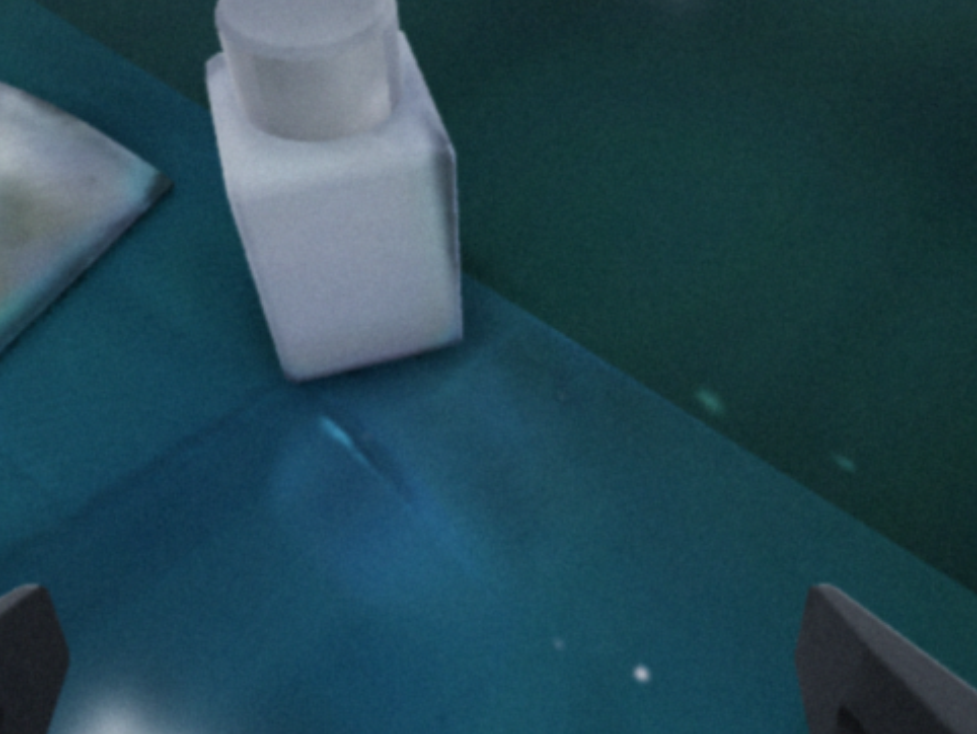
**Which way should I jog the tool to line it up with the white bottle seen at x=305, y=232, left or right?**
left

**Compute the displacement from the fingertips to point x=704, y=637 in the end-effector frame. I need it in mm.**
right by 59 mm / down by 79 mm / forward by 72 mm

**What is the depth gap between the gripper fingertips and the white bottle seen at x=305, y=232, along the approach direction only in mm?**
~117 mm

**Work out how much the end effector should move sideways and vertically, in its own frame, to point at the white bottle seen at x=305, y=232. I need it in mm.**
left by 40 mm / up by 11 mm

